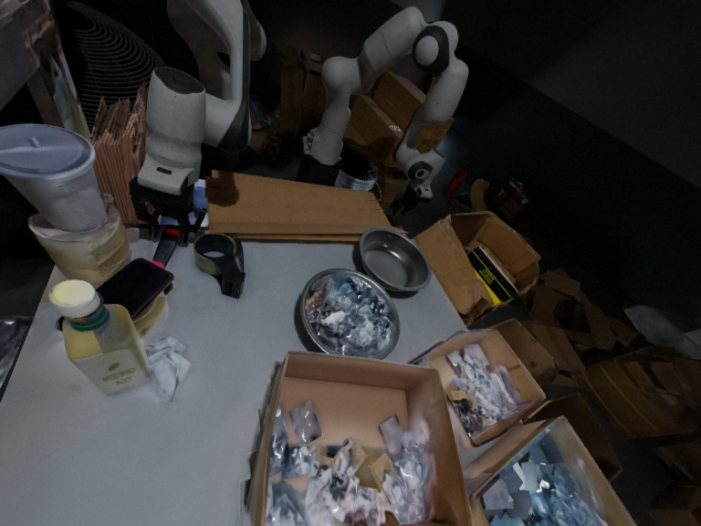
From the camera's viewpoint, is the point at <168, 373> closer in than the brown cardboard box at <242, 199>? True or false? -> True.
Quick one: depth of the empty metal bowl at <388, 257>? -> 91.0 cm.
Can you tell how far the point at <442, 53> is from the camera? -> 73.6 cm.
Tell me if the point at <310, 184> is farther away than the point at <455, 304>. True or false? -> True.
